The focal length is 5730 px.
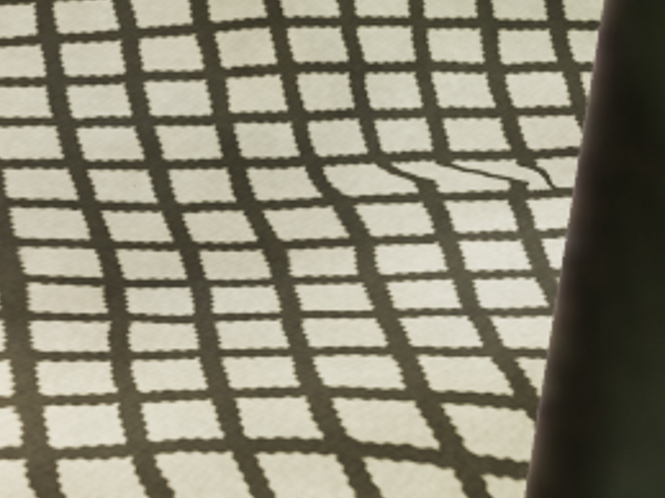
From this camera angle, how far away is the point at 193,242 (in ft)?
2.357

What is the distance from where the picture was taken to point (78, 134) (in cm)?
73.8

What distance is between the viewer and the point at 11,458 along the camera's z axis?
0.673m

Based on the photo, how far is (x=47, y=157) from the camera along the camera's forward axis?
733mm

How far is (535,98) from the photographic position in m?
0.750

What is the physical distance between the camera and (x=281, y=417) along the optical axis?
68.4 centimetres

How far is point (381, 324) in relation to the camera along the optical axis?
70.3 cm

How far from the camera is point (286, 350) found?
696mm

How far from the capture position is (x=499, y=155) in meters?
0.739
